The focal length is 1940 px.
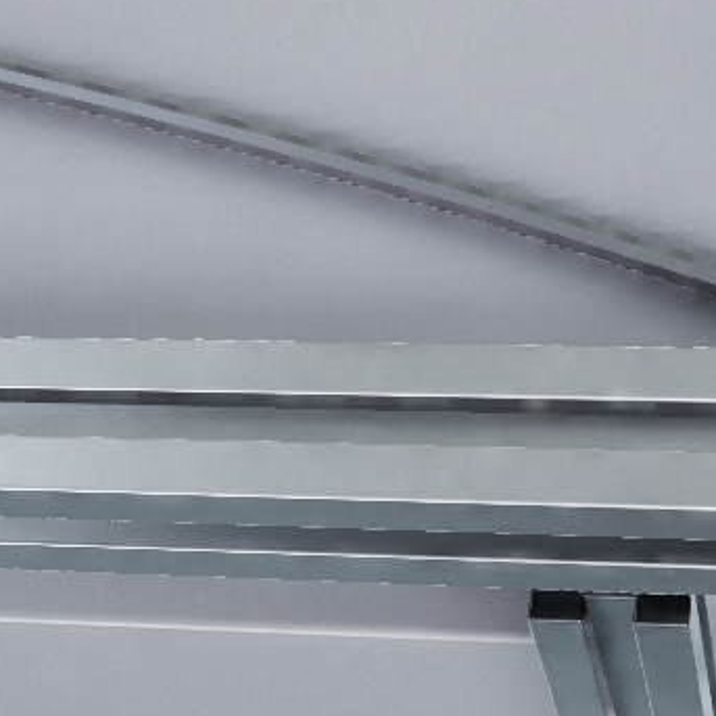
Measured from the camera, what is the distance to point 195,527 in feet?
1.105

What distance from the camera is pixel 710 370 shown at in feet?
1.014

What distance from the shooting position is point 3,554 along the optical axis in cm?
34.7

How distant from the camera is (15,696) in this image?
0.638 meters

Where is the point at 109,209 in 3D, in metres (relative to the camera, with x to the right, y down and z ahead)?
(-0.049, -0.029, 0.387)

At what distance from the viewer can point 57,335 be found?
0.372 metres

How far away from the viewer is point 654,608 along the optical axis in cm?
35.5

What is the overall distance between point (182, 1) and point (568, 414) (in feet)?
0.491

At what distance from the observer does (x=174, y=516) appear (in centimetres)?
32.5

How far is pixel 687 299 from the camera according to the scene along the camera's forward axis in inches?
13.64

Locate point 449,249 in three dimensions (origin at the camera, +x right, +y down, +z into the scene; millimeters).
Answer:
(17, -20, 364)

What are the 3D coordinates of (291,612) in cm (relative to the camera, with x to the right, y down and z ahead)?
(-1.9, 7.3, 56.9)

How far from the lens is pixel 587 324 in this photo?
0.348 m
